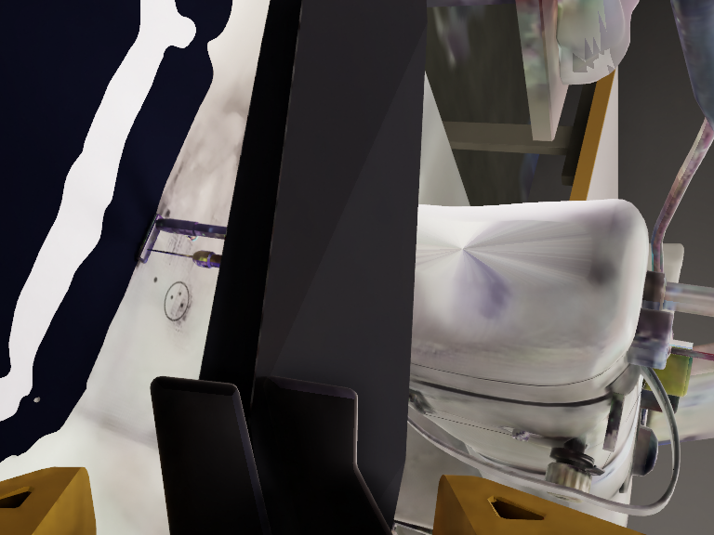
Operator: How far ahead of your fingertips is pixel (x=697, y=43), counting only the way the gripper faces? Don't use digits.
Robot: eighteen centimetres
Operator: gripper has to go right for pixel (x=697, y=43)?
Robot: yes
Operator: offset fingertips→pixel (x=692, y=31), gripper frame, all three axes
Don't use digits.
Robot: thirteen centimetres to the right / three centimetres up / eighteen centimetres forward
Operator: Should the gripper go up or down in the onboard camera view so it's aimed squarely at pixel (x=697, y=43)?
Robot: up
